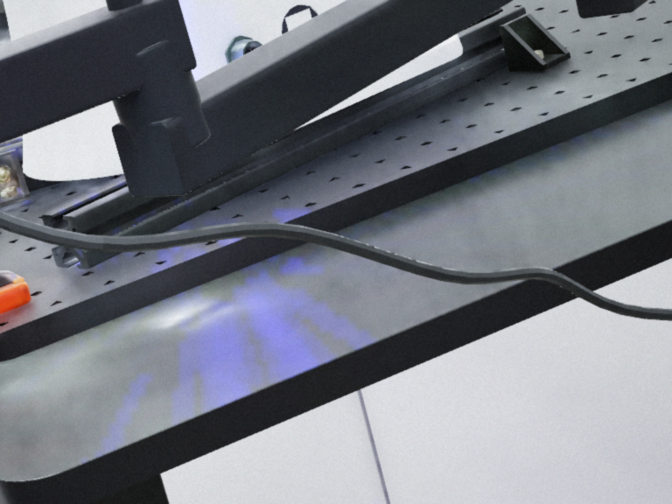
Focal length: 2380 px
1. The point at column 312, row 28: less than 50 inches from camera?
yes
2. The point at column 261, row 136 and the point at column 143, row 261: distance in inches?
about 16.7 inches
3. How far are the point at column 642, row 123 and the point at column 409, row 339 from each other in inches?
about 9.7 inches
